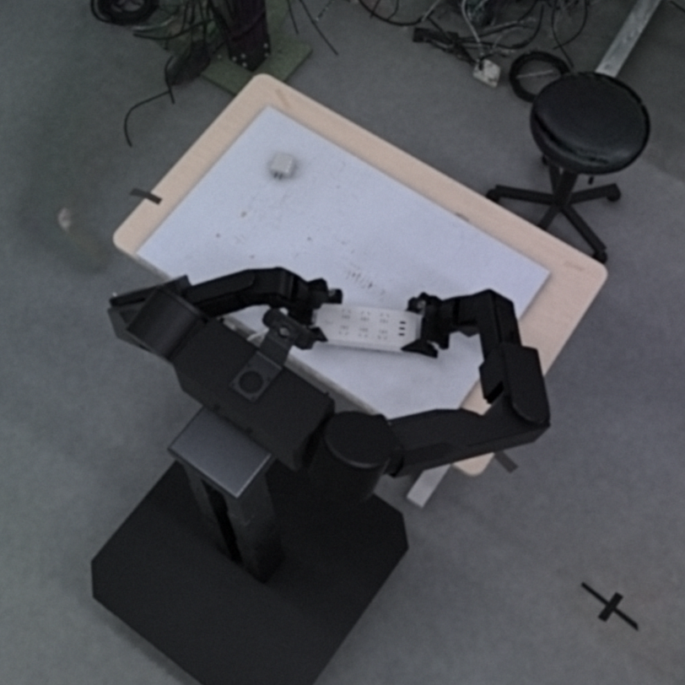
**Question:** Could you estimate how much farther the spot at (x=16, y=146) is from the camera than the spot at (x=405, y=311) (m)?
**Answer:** ~1.08 m

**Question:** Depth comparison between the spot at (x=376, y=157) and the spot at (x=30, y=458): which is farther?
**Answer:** the spot at (x=30, y=458)

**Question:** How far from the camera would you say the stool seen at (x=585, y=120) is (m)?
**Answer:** ~2.71 m

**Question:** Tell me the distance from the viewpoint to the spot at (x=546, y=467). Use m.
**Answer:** ~2.88 m

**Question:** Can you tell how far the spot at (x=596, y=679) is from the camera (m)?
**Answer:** ~2.65 m

